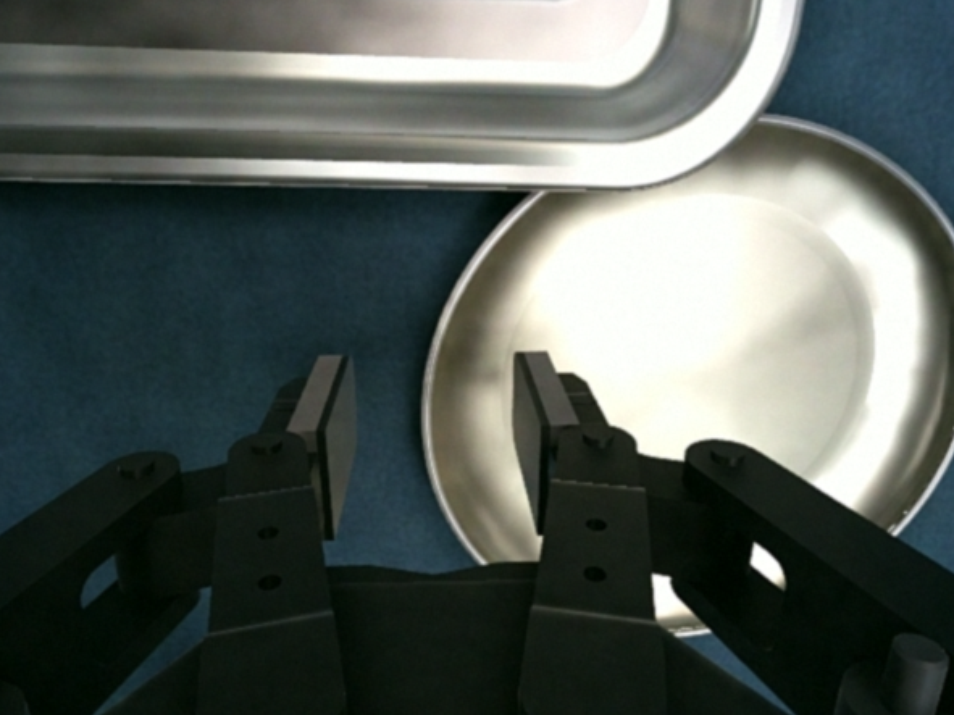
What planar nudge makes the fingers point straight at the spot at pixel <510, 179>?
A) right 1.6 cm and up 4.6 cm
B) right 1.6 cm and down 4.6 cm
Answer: A
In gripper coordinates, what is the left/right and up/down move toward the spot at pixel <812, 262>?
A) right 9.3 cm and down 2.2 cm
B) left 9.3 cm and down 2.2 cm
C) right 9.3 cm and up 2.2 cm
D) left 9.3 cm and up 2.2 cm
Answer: C
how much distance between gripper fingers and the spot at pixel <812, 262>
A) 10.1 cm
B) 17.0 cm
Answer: A
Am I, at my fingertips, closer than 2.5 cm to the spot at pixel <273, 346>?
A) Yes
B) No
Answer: B
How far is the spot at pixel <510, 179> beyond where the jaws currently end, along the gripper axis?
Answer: 1.1 cm
